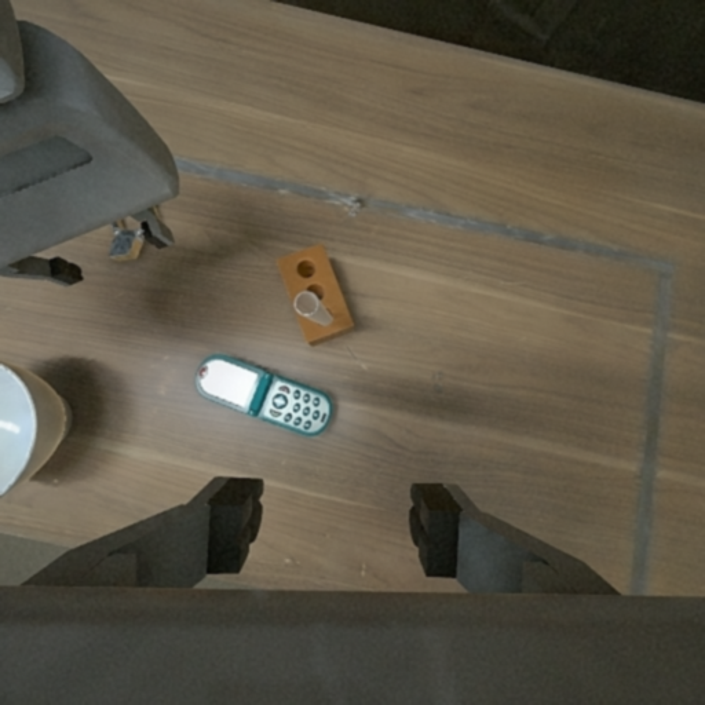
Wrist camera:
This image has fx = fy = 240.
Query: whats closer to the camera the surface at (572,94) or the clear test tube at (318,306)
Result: the clear test tube at (318,306)
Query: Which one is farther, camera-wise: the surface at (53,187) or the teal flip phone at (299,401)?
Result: the teal flip phone at (299,401)
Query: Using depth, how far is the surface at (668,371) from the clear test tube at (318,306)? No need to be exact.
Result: 0.45 m
